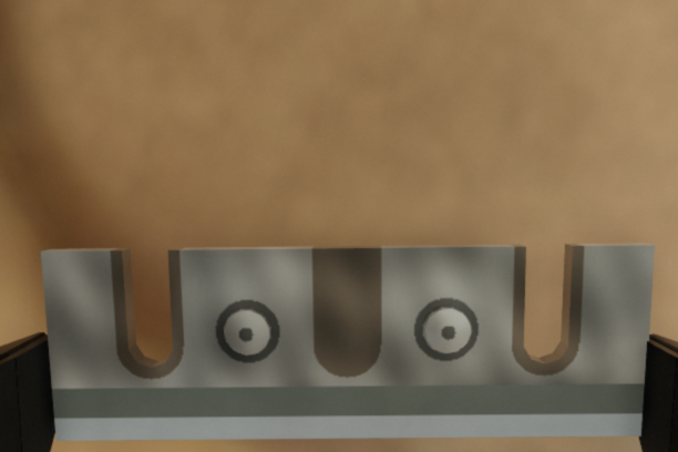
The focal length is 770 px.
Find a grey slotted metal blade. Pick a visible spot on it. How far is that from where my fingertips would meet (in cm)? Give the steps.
Where the fingertips would meet: pixel (348, 424), depth ≈ 11.5 cm
Grey slotted metal blade: pixel (402, 369), depth ≈ 10.9 cm
Forward = object depth - fingertip depth = 10.9 - 11.5 = -0.6 cm
Right of the fingertips ≈ 0.8 cm
Down from the fingertips ≈ -0.9 cm
Distance = sqrt(forward^2 + right^2 + down^2) = sqrt((-0.6)^2 + 0.8^2 + (-0.9)^2) = 1.3 cm
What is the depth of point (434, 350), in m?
0.108
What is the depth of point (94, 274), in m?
0.107
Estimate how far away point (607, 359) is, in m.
0.108
